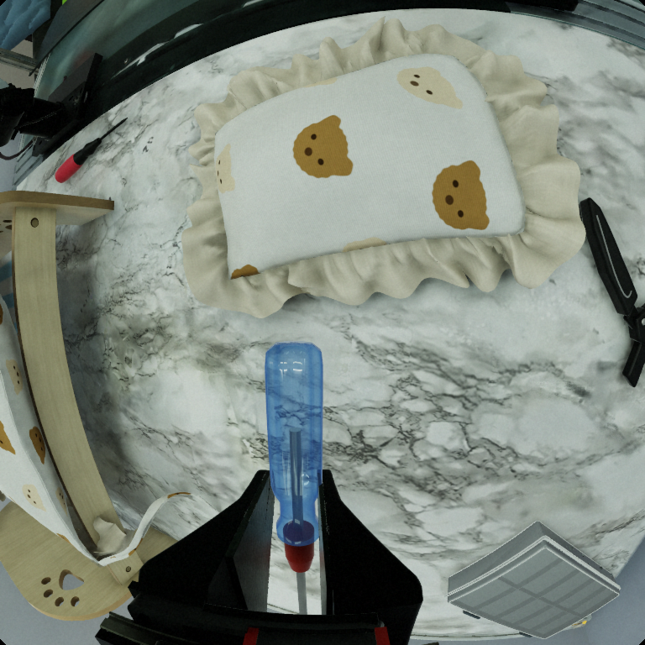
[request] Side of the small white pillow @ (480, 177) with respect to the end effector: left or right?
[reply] right
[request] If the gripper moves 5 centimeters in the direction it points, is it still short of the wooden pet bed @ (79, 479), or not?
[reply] yep
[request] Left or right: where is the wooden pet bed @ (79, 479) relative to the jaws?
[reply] left
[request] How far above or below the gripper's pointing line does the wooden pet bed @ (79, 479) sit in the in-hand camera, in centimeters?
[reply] 9.8 centimeters down
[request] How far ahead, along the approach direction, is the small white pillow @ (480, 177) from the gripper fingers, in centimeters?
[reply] 1.1 centimeters
